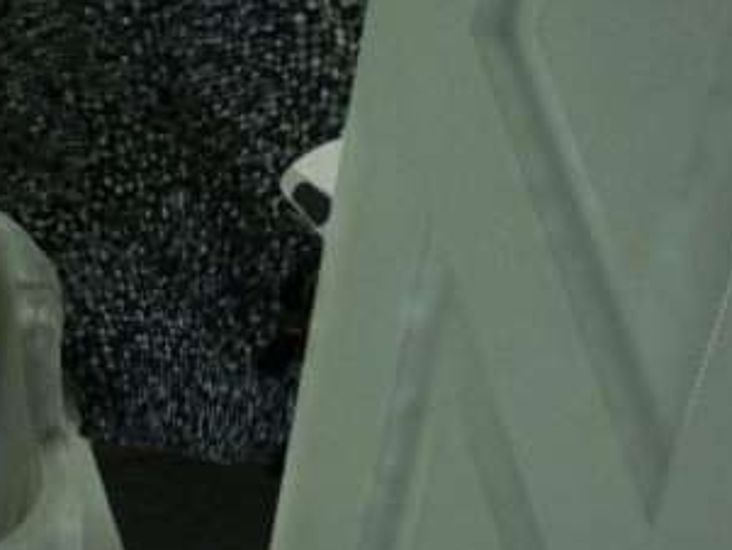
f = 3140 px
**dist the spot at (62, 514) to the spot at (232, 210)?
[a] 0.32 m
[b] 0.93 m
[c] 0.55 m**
[c] 0.55 m

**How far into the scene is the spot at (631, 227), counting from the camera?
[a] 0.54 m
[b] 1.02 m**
[b] 1.02 m

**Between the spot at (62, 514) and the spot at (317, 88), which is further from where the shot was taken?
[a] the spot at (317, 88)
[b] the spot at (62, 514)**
[a] the spot at (317, 88)

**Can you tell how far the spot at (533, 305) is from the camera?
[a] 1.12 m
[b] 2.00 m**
[a] 1.12 m

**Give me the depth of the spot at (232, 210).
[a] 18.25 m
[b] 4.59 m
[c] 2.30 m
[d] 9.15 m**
[c] 2.30 m

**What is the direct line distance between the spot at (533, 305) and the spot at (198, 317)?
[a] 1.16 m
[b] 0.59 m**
[a] 1.16 m

